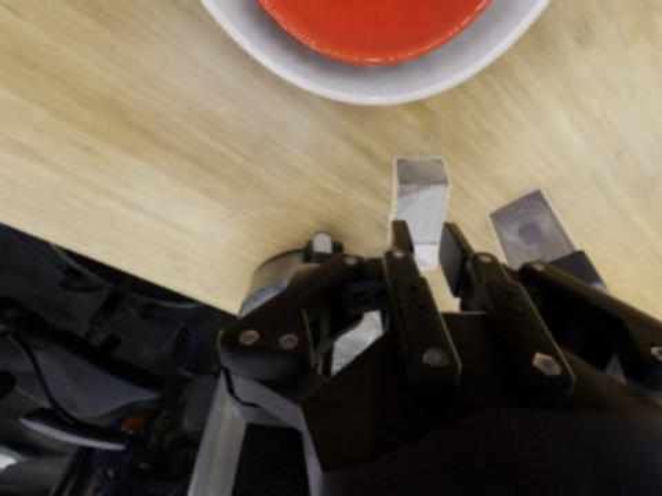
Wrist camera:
1. How far from the camera would you say the office chair seen at 95,380 is?
Maybe 51.0 in.
2. How far from the camera would you say the spot at 175,143 is?
Maybe 9.5 in.
3. How far from the camera would you say the spot at 29,342 is?
Maybe 43.7 in.
4. How far from the camera would you say the spot at 152,124 is?
Maybe 9.2 in.
5. How far from the camera would you say the spot at 655,307 is?
Maybe 12.2 in.
